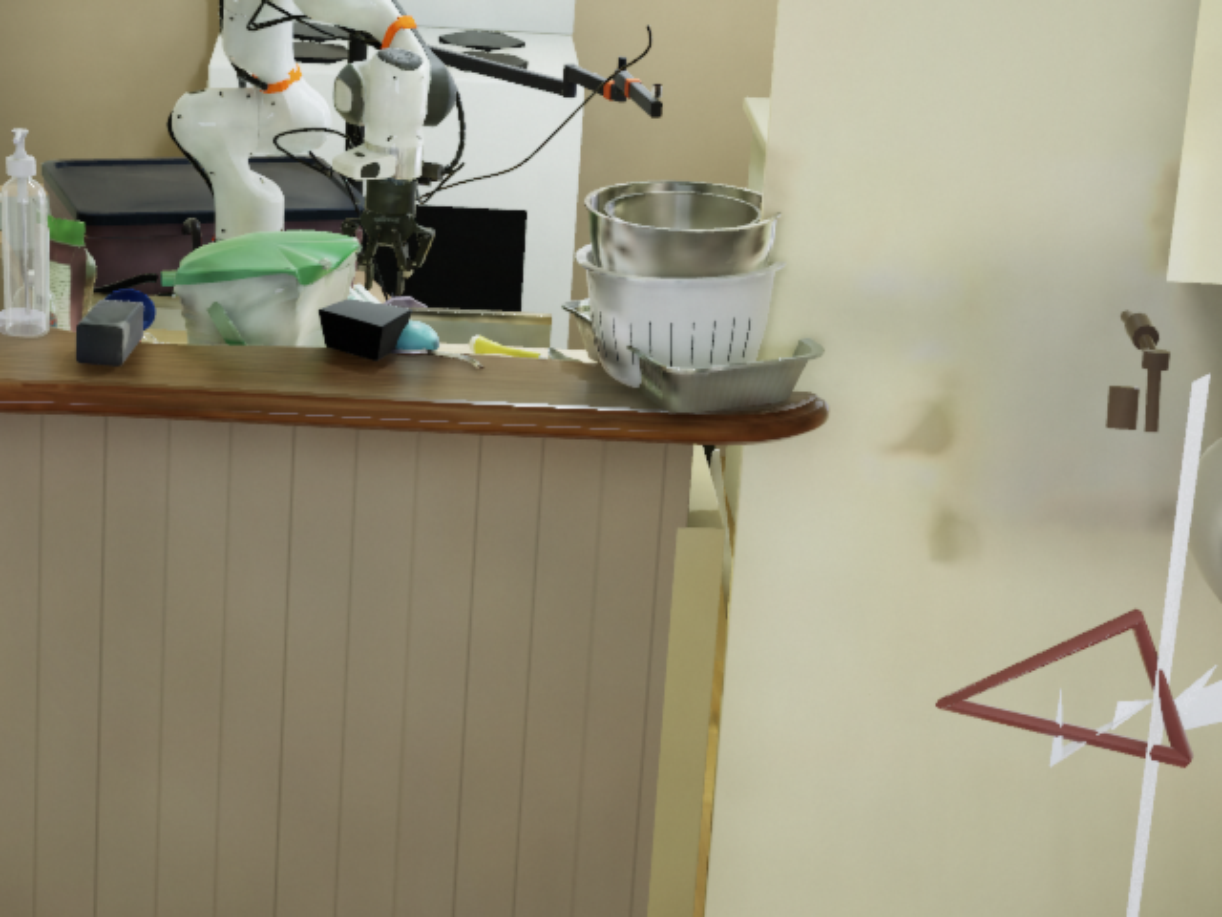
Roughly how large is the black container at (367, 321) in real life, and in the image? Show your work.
True size ≈ 15.6 cm
Opposite edges: (321, 322), (438, 342)
Apparent size = √((438 - 321)² + (342 - 322)²) = 119 px
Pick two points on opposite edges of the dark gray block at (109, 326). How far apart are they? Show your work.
True size ≈ 7.2 cm
Opposite edges: (89, 311), (135, 345)
Apparent size = √((135 - 89)² + (345 - 311)²) = 57 px
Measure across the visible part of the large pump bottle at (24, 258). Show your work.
True size ≈ 20.6 cm
Opposite edges: (24, 178), (24, 338)
Apparent size = 338 - 178 = 160 px
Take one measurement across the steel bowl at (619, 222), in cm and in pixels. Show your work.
True size ≈ 23.2 cm
Opposite edges: (590, 230), (774, 230)
Apparent size = 774 - 590 = 184 px
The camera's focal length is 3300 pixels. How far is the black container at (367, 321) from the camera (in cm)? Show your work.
Depth = focal length · true size / apparent size = 3300 · 15.6 / 119 = 432.6 cm
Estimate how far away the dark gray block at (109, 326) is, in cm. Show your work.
Depth = focal length · true size / apparent size = 3300 · 7.2 / 57 = 416.8 cm
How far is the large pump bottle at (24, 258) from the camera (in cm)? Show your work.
Depth = focal length · true size / apparent size = 3300 · 20.6 / 160 = 424.9 cm
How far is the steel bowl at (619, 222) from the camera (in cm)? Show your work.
Depth = focal length · true size / apparent size = 3300 · 23.2 / 184 = 416.1 cm
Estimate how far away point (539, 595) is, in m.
4.266
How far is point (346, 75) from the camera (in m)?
4.818
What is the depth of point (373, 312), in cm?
428.3
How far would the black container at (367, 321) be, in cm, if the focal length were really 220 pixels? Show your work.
Depth = focal length · true size / apparent size = 220 · 15.6 / 119 = 28.8 cm
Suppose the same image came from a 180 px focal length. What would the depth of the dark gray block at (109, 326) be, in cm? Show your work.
Depth = focal length · true size / apparent size = 180 · 7.2 / 57 = 22.7 cm
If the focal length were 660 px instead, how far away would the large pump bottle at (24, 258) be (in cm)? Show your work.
Depth = focal length · true size / apparent size = 660 · 20.6 / 160 = 85.0 cm
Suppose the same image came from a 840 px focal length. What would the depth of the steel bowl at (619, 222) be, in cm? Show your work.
Depth = focal length · true size / apparent size = 840 · 23.2 / 184 = 105.9 cm
